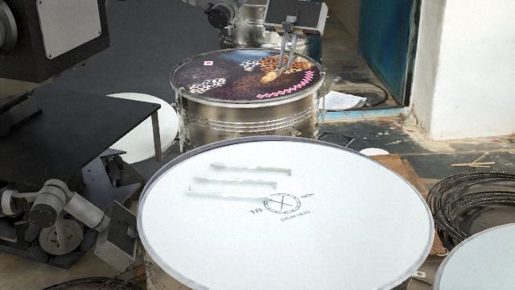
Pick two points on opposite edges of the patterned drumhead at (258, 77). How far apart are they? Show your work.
Actual size ≈ 41.3 cm
Edges: (169, 77), (324, 77)
Size in the image = 324 - 169 = 155 px
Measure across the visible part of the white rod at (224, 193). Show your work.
Actual size ≈ 14.8 cm
Edges: (185, 191), (273, 197)
Size in the image = sqrt((273 - 185)^2 + (197 - 191)^2) = 88 px
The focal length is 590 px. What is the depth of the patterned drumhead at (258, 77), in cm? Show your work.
Distance = focal length * actual size / size in the image = 590 * 41.3 / 155 = 157.2 cm
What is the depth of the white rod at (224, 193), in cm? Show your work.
Distance = focal length * actual size / size in the image = 590 * 14.8 / 88 = 99.2 cm
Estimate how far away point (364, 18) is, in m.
2.97
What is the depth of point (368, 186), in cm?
103.6
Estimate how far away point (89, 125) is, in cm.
162.4
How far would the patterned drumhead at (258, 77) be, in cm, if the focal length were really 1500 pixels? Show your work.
Distance = focal length * actual size / size in the image = 1500 * 41.3 / 155 = 399.7 cm
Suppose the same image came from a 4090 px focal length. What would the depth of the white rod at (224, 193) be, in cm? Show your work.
Distance = focal length * actual size / size in the image = 4090 * 14.8 / 88 = 687.9 cm
